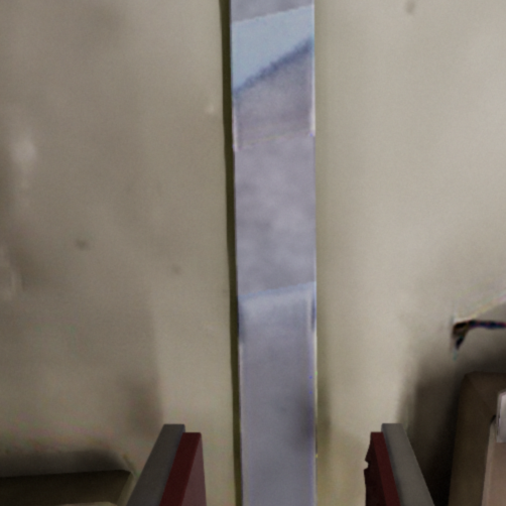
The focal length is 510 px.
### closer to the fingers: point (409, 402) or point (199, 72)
point (409, 402)

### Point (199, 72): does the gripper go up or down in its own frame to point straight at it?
up

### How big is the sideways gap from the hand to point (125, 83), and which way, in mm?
left 30

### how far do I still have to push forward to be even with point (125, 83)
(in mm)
29

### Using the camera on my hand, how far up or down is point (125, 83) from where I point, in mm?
up 65

